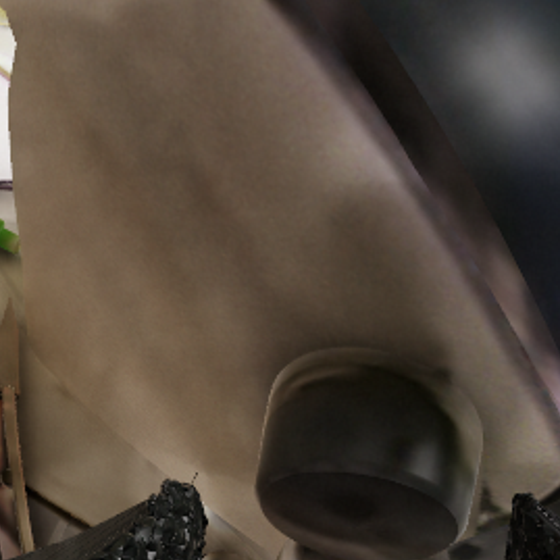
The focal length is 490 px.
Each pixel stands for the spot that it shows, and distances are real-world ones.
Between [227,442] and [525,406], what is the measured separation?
0.087 meters

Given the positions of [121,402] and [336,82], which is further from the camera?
[121,402]

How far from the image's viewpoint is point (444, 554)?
0.132m

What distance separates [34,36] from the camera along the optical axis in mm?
89

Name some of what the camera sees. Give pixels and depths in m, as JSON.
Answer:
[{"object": "metal thread snips", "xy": [5, 488], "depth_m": 0.140}, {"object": "dark cylindrical knob", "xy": [352, 463], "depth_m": 0.084}]

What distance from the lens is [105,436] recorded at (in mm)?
175

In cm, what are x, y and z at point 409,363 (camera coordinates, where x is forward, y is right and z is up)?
(9.9, 2.7, -1.7)

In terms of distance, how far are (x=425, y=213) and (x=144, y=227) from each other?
62 millimetres

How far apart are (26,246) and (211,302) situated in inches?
2.81

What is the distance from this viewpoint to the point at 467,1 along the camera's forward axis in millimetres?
58

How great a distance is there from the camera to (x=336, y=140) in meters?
0.080

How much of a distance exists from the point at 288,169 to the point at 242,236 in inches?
0.72

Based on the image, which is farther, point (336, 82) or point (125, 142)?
point (125, 142)

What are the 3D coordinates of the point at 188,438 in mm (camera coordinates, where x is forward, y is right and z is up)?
(150, -31, -50)

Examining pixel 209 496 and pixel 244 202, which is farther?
pixel 209 496

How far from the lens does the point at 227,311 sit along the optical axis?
0.112m

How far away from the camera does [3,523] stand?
13.2cm

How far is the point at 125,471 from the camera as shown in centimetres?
17.1
